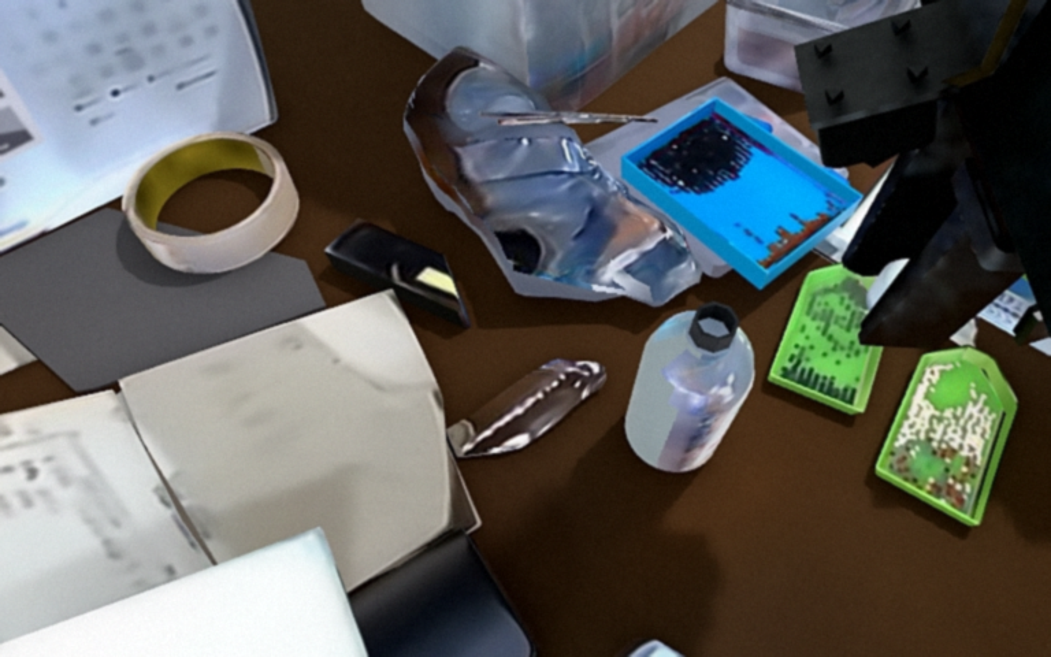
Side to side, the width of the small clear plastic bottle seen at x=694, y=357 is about 44 millimetres.
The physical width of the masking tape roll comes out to 90 millimetres.
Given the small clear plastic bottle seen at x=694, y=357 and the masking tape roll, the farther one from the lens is the masking tape roll.
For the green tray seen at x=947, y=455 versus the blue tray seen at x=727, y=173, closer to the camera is the green tray.
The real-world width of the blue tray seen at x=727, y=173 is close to 113 millimetres.
